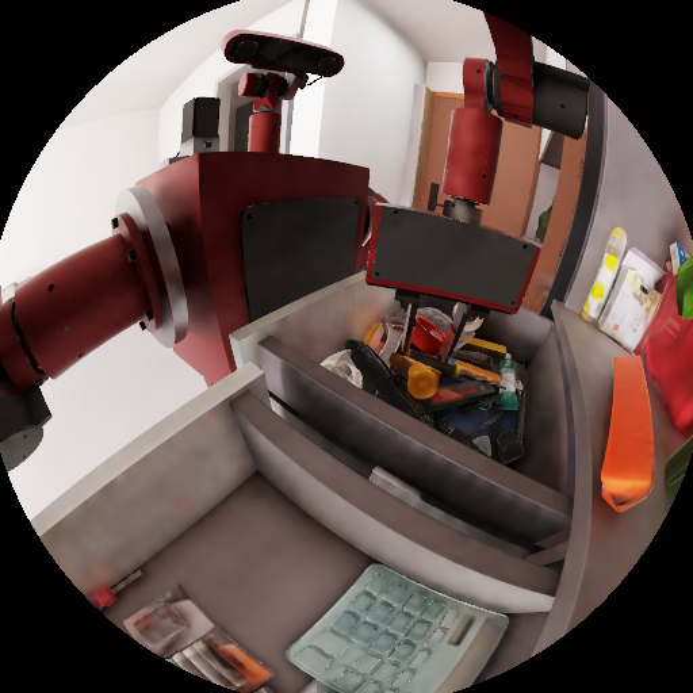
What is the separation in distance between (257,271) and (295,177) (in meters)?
0.110

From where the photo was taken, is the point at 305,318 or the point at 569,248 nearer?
the point at 305,318

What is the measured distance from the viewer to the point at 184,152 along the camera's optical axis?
27.2 cm

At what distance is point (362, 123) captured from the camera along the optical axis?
1.136 m

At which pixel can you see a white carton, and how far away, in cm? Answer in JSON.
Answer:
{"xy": [621, 324], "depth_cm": 22.4}

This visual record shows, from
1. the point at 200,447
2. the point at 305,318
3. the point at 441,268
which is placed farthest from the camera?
the point at 305,318

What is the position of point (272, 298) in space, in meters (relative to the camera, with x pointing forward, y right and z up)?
(0.264, -0.081, 0.053)

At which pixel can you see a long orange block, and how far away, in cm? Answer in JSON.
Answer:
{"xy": [626, 385], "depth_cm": 11.5}

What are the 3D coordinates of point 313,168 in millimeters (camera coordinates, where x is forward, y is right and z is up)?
(233, -38, 203)

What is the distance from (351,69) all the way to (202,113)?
1.386 meters

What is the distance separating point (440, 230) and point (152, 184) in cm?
29.1

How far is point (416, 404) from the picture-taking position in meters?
0.259

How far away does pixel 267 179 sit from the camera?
0.620 ft

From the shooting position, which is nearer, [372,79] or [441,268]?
[441,268]

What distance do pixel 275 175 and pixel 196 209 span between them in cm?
8.8

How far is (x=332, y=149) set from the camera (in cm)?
110.0

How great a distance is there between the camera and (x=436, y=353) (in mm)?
354

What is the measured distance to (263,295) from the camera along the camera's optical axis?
24.8cm

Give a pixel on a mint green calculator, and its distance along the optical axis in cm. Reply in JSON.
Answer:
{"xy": [391, 615], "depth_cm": 10.6}

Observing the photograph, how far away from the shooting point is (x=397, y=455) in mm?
167
